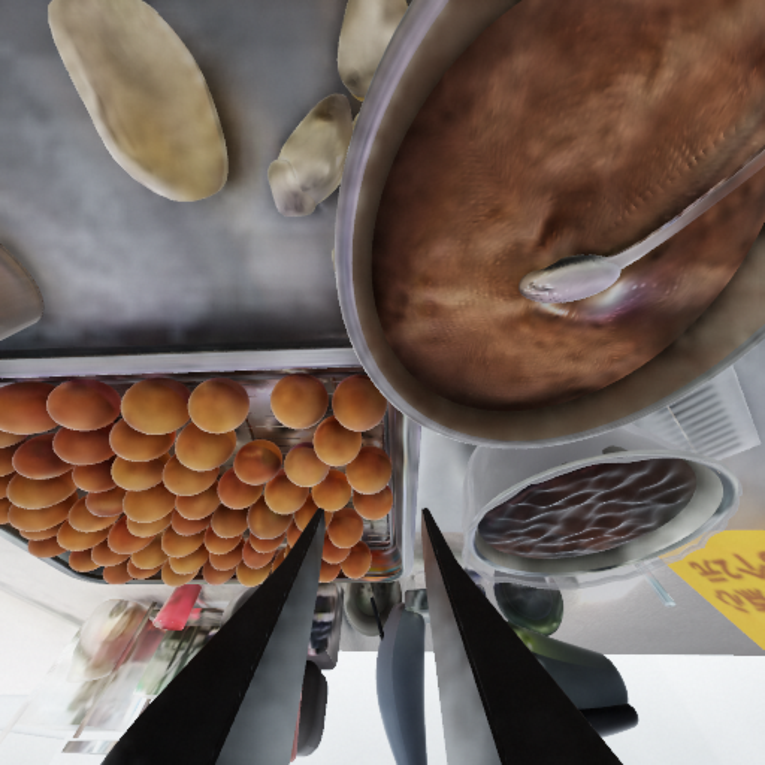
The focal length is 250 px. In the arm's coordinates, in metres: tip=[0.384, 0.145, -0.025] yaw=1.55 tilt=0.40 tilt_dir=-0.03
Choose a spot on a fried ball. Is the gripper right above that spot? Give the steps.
Fried ball: pixel (263, 466)
Where the gripper would land: (376, 424)
Error right in the picture ≈ -0.088 m
Error up in the picture ≈ -0.046 m
Picture right, in the arm's axes = (cos(yaw), sin(yaw)) = (cos(1.55), sin(1.55)) = (0.021, 1.000)
Picture up, in the arm's axes = (-sin(yaw), cos(yaw)) = (-1.000, 0.021)
Move = error right · picture right + error up · picture up = -0.088 · (0.021, 1.000) + (-0.046) · (-1.000, 0.021) = (0.044, -0.089) m
Goal = tip + move = (0.384, 0.145) + (0.044, -0.089) = (0.428, 0.056) m
Distance to move = √(0.044² + (-0.089)²) = 0.099 m
Lined up (within 0.02 m)? 0.099 ≥ 0.02, so no
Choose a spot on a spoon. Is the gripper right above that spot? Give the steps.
Spoon: pixel (575, 284)
Where the gripper would land: (376, 424)
Error right in the picture ≈ 0.086 m
Error up in the picture ≈ 0.092 m
Picture right, in the arm's axes = (cos(yaw), sin(yaw)) = (cos(1.55), sin(1.55)) = (0.021, 1.000)
Picture up, in the arm's axes = (-sin(yaw), cos(yaw)) = (-1.000, 0.021)
Move = error right · picture right + error up · picture up = 0.086 · (0.021, 1.000) + 0.092 · (-1.000, 0.021) = (-0.090, 0.088) m
Goal = tip + move = (0.384, 0.145) + (-0.090, 0.088) = (0.294, 0.233) m
Distance to move = √((-0.090)² + 0.088²) = 0.126 m
Lined up (within 0.02 m)? 0.126 ≥ 0.02, so no
